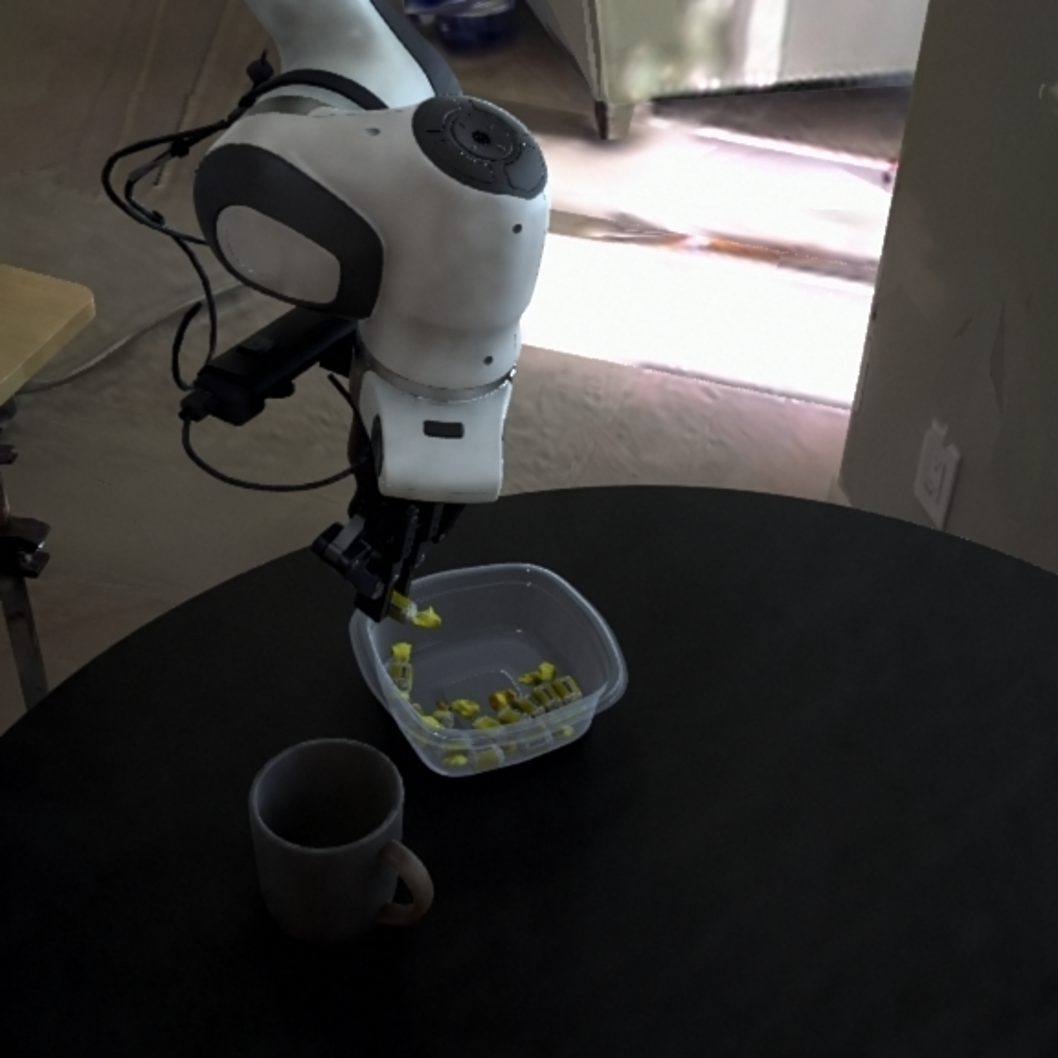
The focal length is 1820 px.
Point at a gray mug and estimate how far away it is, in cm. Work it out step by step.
Location: (333, 823)
Opposite edges: (304, 742), (361, 938)
Apparent size = √((361 - 304)² + (938 - 742)²) = 204 px
Actual size ≈ 12.5 cm
Distance from the camera = focal length · actual size / apparent size = 1820 · 12.5 / 204 = 111.5 cm
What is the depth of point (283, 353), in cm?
100.0
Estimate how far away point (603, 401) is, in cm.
281.8
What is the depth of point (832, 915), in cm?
117.9
